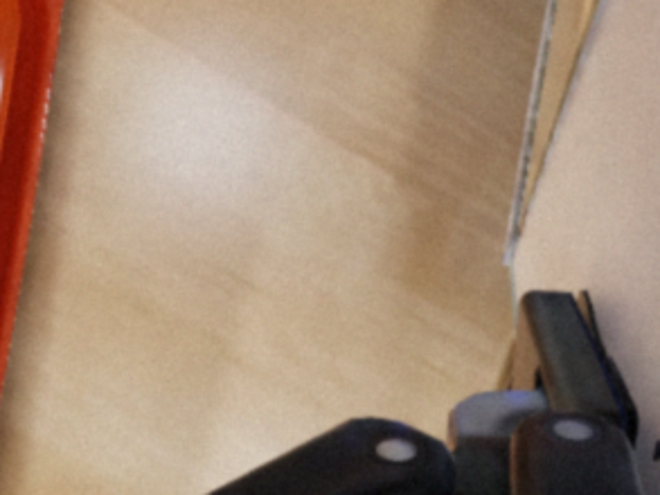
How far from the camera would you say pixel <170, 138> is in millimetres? 301 millimeters.
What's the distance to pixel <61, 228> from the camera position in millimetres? Around 284 millimeters.
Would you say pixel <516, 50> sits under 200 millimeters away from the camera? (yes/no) no
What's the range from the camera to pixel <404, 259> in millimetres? Looks like 317 millimeters.
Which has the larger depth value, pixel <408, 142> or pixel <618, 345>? That would be pixel <408, 142>.
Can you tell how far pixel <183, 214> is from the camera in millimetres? Pixel <183, 214> sits about 296 millimeters away.
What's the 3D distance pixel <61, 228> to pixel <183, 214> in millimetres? Best guess: 30 millimeters.
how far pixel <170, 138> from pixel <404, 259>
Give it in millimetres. I'd say 68 millimeters.
